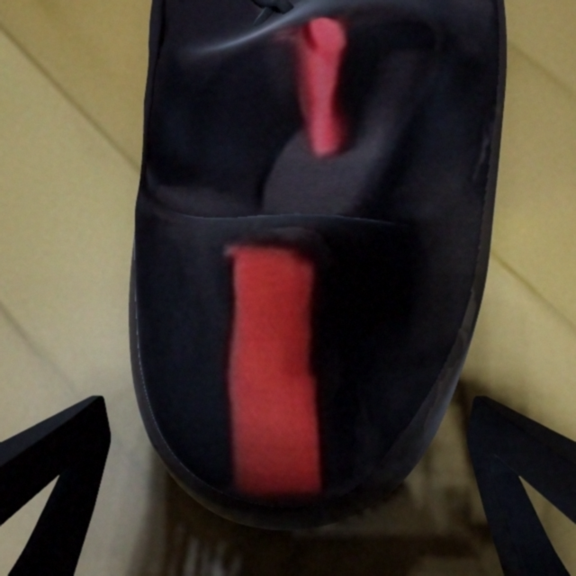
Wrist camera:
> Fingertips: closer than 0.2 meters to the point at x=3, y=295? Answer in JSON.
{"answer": true}
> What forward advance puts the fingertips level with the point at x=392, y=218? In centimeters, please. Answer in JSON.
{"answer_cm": 2.0}
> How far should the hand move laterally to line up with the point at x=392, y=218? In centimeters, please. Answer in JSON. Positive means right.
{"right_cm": 2.6}
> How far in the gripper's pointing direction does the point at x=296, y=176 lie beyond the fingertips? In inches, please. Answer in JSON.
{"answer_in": 1.5}
